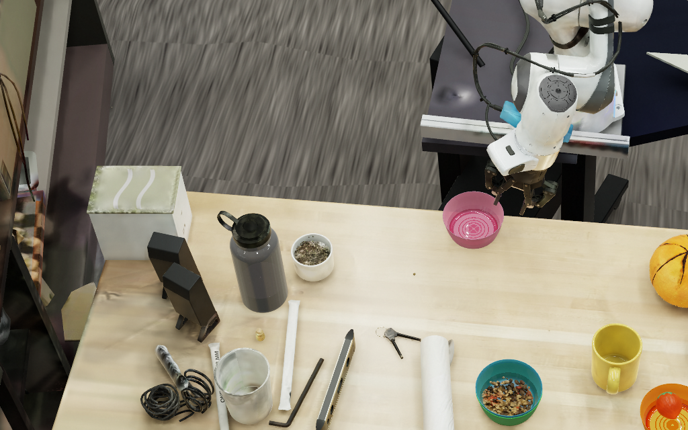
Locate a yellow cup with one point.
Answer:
(623, 367)

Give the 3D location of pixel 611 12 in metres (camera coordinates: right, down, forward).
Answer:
(0.470, -0.356, 2.704)

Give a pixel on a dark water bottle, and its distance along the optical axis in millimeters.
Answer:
(272, 288), 2880 millimeters

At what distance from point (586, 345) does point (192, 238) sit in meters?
0.808

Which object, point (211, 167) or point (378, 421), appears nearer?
point (378, 421)

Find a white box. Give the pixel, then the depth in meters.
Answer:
(113,209), 2.921 meters

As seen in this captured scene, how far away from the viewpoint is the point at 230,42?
475.0 centimetres

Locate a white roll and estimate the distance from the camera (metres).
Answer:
[438,385], 2.741 metres

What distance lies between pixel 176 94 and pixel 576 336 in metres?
2.112

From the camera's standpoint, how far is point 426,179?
4.342 meters

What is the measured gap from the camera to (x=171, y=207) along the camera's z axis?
2913 mm

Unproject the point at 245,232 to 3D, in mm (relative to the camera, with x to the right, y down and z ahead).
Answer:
(-179, 31, 2791)

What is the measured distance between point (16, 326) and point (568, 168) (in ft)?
4.509

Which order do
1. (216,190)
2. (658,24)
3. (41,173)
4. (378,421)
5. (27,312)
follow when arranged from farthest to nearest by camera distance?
(216,190), (41,173), (27,312), (658,24), (378,421)

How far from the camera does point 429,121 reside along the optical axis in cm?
321.9

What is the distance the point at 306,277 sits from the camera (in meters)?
2.958

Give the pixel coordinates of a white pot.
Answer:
[319,270]

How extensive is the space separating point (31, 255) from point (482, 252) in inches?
51.67

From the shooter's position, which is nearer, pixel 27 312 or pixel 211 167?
pixel 27 312

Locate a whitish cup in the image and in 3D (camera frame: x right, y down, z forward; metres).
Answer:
[245, 401], at (-0.173, 0.329, 2.708)

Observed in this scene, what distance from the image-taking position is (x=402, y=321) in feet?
9.501

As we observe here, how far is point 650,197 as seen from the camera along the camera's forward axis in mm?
4221

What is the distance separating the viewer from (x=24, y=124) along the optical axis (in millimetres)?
3615
